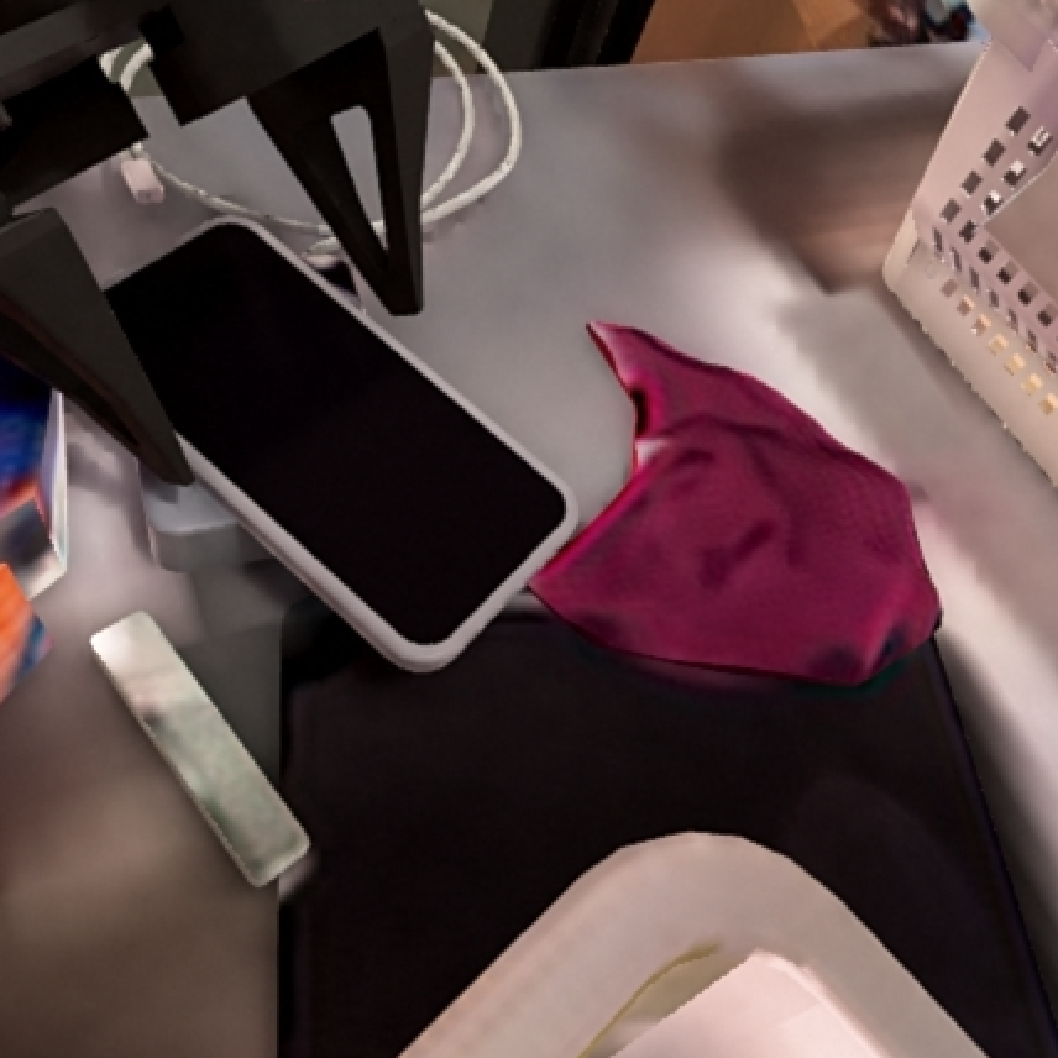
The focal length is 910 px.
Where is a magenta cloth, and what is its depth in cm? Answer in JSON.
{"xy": [752, 473], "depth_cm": 32.3}
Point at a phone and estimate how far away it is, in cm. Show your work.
Position in the image: (268, 342)
Edge pixels: (139, 262), (508, 600)
Span in pixels = √((508 - 139)² + (600 - 262)²) = 500 px
Real span ≈ 15.2 cm
Depth = focal length · real span / span in pixels = 910 · 15.2 / 500 = 27.7 cm
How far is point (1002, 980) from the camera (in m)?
0.271
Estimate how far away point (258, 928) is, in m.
0.238
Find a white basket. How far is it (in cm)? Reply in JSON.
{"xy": [1024, 53], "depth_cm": 29.4}
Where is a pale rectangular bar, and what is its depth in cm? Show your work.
Position in the image: (211, 745)
Edge pixels: (111, 625), (284, 867)
Span in pixels = √((284 - 111)² + (867 - 625)²) = 297 px
Real span ≈ 8.2 cm
Depth = focal length · real span / span in pixels = 910 · 8.2 / 297 = 25.1 cm
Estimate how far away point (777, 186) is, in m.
0.418
